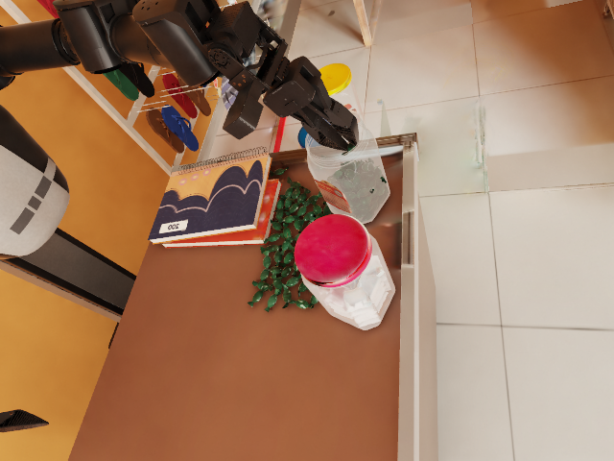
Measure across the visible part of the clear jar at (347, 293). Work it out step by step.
Actual size ≈ 12.5 cm
Edges: (324, 307), (388, 271)
Size in pixels = √((388 − 324)² + (307 − 271)²) = 73 px
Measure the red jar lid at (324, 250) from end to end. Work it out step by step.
Actual size ≈ 11.4 cm
Edges: (294, 250), (371, 250)
Size in pixels = 371 − 294 = 77 px
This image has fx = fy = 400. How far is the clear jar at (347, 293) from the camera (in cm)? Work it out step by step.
Distance = focal length × actual size ÷ size in pixels = 400 × 12.5 ÷ 73 = 68.5 cm
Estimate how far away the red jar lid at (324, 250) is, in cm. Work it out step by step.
Distance = focal length × actual size ÷ size in pixels = 400 × 11.4 ÷ 77 = 59.2 cm
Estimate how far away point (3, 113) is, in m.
0.787
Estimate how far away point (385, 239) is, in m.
0.778
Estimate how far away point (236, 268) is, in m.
0.863
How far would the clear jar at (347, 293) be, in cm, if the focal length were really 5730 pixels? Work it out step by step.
Distance = focal length × actual size ÷ size in pixels = 5730 × 12.5 ÷ 73 = 981.2 cm
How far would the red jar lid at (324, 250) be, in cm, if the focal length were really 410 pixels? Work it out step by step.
Distance = focal length × actual size ÷ size in pixels = 410 × 11.4 ÷ 77 = 60.7 cm
